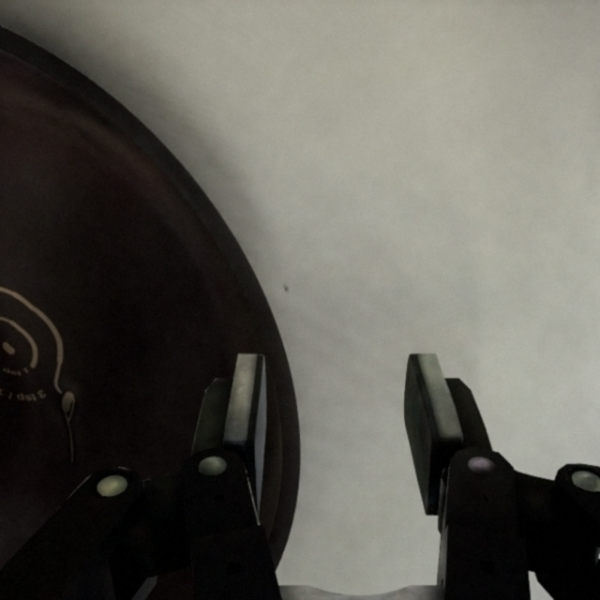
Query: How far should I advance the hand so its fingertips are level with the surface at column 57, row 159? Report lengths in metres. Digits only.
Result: 0.134
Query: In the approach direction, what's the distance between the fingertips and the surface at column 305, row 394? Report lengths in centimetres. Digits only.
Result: 10.3
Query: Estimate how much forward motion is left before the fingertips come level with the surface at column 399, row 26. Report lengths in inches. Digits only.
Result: 4.5
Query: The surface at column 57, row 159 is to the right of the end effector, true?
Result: no
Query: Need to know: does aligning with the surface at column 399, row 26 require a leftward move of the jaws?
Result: no
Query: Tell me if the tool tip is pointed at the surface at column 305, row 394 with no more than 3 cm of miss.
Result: no
